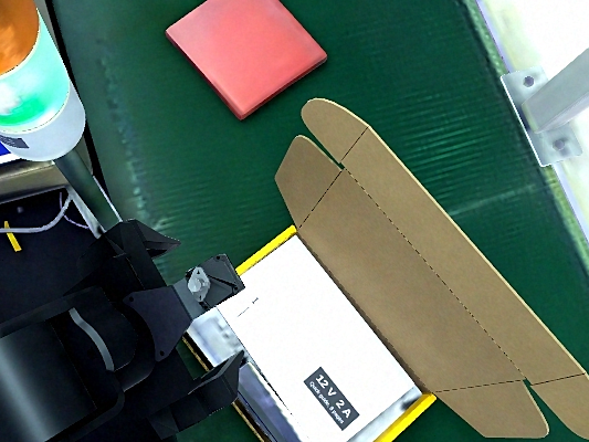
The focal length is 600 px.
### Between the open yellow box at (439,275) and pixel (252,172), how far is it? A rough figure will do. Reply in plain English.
About 11 inches apart.

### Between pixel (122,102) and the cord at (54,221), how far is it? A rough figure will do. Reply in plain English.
About 6 inches apart.

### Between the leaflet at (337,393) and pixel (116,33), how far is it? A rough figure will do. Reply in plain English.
About 17 inches apart.

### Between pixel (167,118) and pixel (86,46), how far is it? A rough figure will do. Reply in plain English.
About 5 inches apart.

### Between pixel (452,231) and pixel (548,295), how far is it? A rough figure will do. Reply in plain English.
About 12 inches apart.

